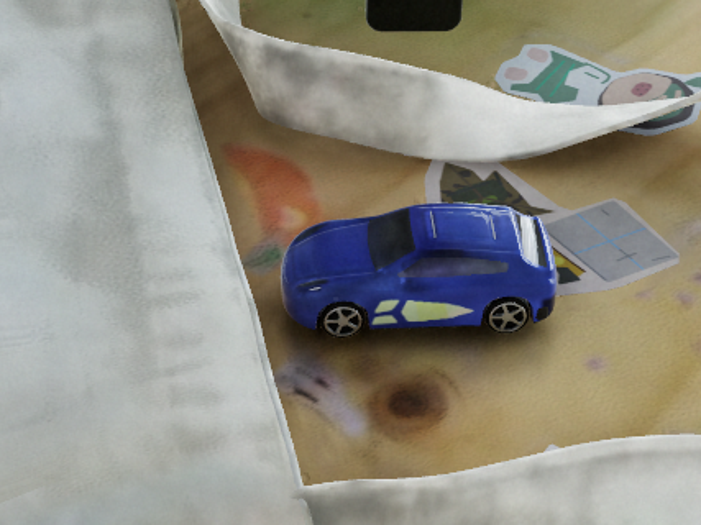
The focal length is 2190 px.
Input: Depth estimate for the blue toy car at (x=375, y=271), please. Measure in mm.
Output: 542mm
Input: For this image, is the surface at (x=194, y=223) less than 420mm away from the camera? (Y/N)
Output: N
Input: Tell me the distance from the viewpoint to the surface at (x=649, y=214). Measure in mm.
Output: 594mm
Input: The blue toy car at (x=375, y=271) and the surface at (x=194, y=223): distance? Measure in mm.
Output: 57mm
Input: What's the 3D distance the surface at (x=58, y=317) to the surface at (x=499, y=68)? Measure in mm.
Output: 173mm
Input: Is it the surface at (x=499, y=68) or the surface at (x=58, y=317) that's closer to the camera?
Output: the surface at (x=58, y=317)
